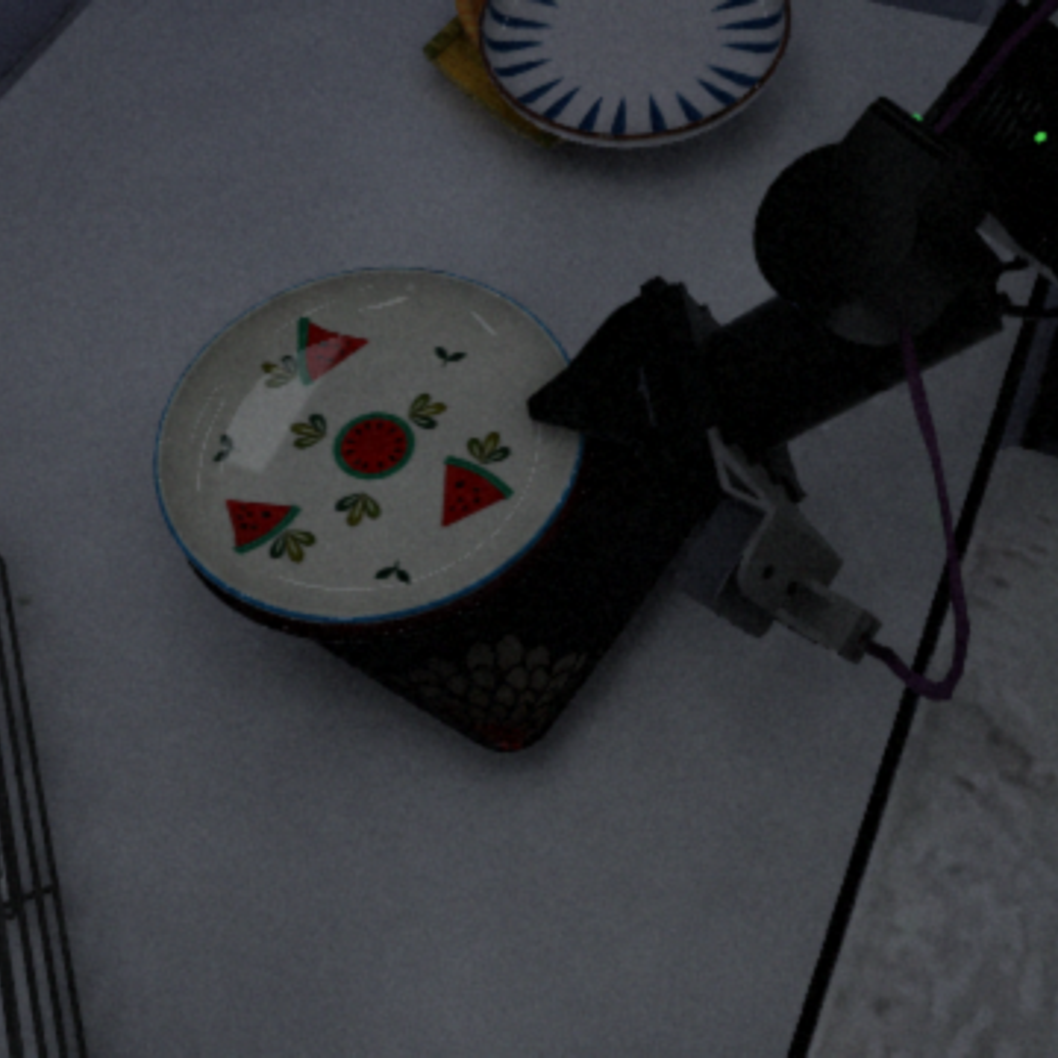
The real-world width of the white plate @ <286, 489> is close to 0.177 metres.
